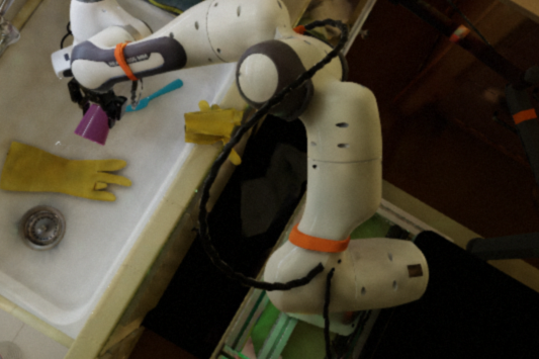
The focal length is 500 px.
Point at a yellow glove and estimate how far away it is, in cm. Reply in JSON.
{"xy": [52, 168], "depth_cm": 122.6}
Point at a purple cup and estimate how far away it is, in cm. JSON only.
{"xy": [96, 131], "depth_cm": 116.8}
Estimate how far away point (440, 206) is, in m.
2.059
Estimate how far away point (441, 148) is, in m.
2.119
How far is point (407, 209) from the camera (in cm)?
120.6
